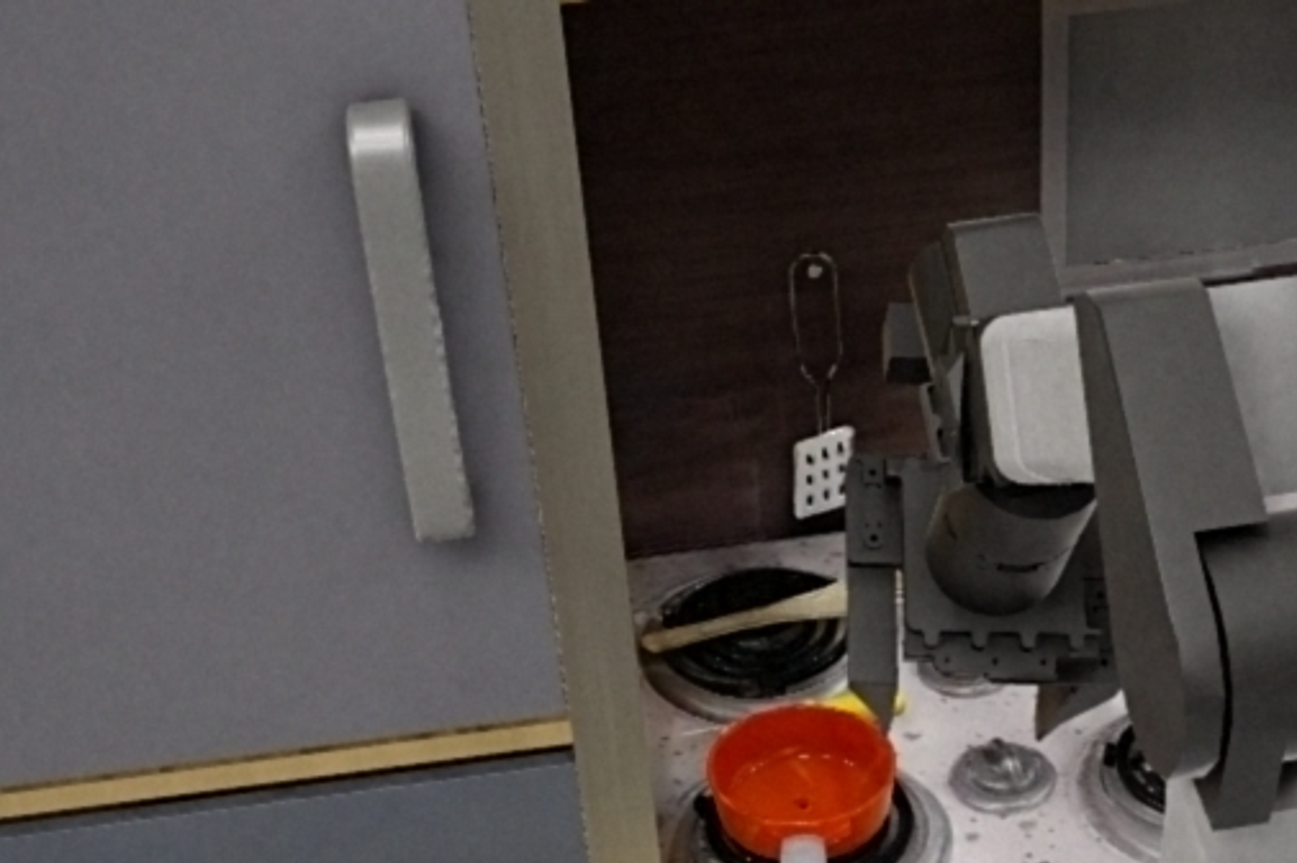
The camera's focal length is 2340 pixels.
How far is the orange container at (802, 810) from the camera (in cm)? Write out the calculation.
True size ≈ 8.4 cm
Edges: (745, 845), (896, 754)
Size in the image = √((896 − 745)² + (845 − 754)²) = 176 px
Depth = focal length × true size ÷ size in the image = 2340 × 8.4 ÷ 176 = 111.7 cm
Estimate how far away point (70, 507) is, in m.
0.854
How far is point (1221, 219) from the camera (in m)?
1.271
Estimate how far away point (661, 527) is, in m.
1.340
